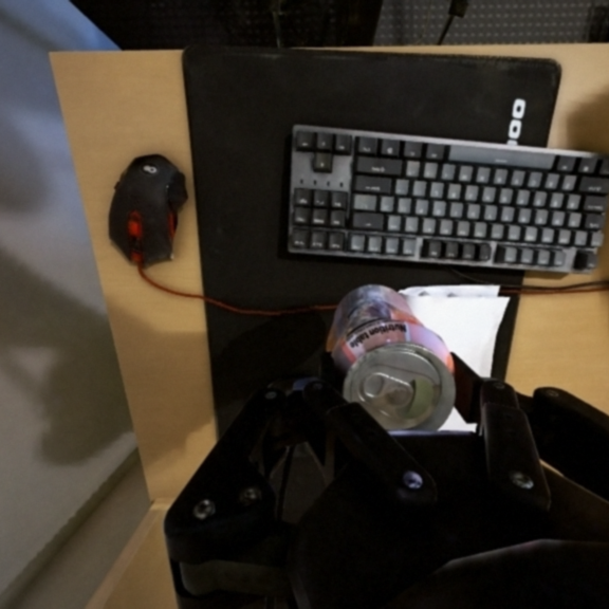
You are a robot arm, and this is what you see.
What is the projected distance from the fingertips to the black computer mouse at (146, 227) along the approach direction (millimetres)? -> To be level with the black computer mouse at (146, 227), the gripper must still advance 165 mm.
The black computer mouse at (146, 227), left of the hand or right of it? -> In this image, the black computer mouse at (146, 227) sits on the gripper's left.
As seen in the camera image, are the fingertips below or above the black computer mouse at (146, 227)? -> The fingertips appear below the black computer mouse at (146, 227) in the camera image.
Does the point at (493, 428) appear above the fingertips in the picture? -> No.
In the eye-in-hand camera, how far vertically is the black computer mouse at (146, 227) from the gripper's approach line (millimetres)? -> The TCP, moving up or down in the tool frame to center on the black computer mouse at (146, 227), needs to go 82 mm up.
